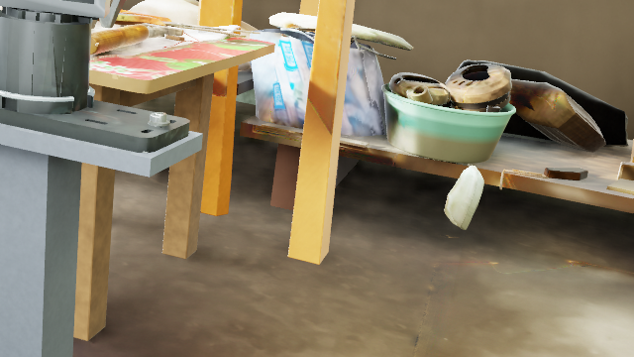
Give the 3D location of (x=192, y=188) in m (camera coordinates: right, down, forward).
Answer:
(-0.180, 0.015, 1.077)

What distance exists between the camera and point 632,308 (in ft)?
3.830

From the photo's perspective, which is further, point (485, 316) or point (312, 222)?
point (312, 222)

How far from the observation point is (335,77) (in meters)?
1.061

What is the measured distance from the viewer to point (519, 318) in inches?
42.36

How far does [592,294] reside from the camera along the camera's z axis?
1.202 meters

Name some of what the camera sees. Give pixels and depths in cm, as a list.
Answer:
- green round basin (412, 128): 122.1 cm

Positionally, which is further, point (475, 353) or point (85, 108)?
point (475, 353)

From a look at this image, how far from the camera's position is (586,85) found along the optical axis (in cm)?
165.1

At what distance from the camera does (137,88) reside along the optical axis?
0.694 metres

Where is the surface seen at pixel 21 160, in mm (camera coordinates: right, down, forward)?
(-200, -12, 504)

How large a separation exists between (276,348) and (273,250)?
30.3 cm

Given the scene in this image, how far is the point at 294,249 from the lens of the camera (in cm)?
116.3

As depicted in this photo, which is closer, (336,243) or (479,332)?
(479,332)

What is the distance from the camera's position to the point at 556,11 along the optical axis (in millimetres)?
1629

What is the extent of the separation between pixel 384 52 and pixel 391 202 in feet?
1.373

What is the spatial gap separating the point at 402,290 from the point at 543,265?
0.321 meters

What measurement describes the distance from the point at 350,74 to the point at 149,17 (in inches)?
15.47
